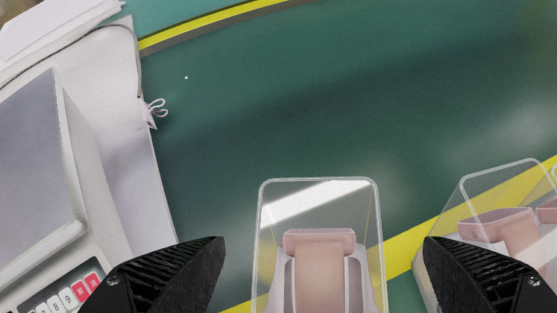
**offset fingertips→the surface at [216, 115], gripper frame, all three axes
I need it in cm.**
Left: 12.9 cm; up: 1.9 cm; forward: 26.7 cm.

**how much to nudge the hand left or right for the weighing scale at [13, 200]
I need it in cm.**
Left: 24.6 cm.

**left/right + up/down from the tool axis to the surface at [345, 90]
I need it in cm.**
Right: 2.4 cm; up: 4.4 cm.

